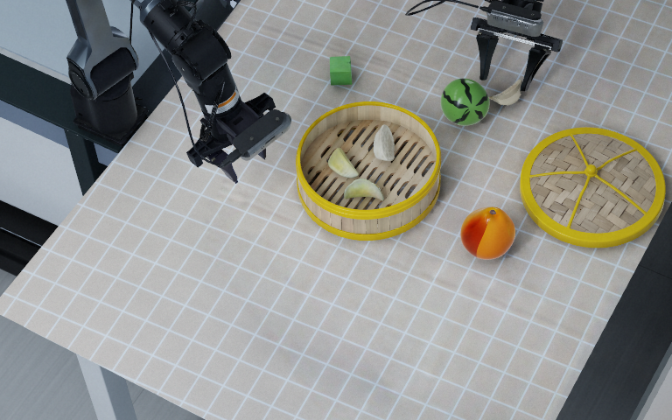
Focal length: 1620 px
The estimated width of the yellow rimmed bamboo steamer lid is 0.7 feet.
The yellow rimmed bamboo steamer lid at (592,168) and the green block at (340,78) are 1.4 feet apart.
